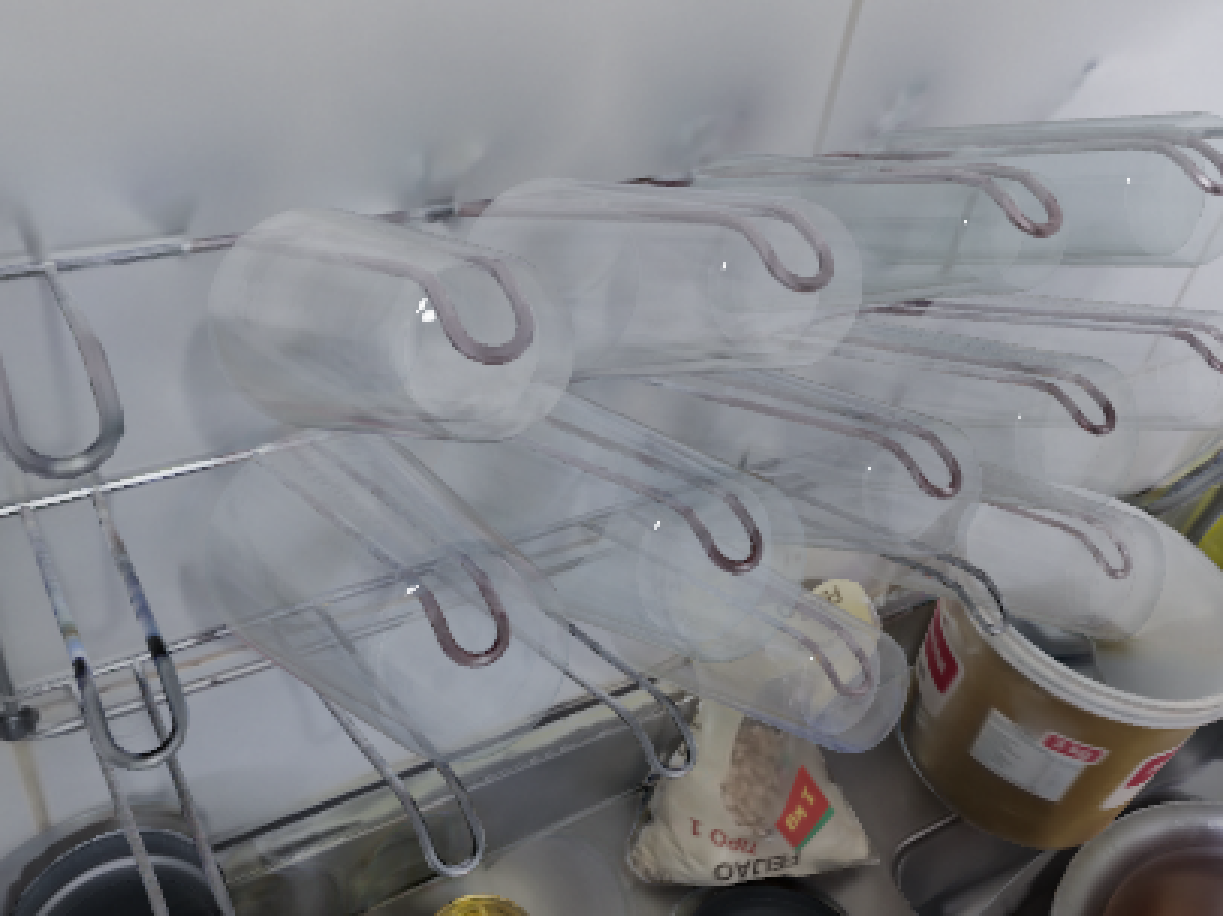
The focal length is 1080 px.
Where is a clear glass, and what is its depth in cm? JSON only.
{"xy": [679, 272], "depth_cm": 25.7}
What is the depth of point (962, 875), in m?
0.80
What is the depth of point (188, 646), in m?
0.45
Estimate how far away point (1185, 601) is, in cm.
71.7
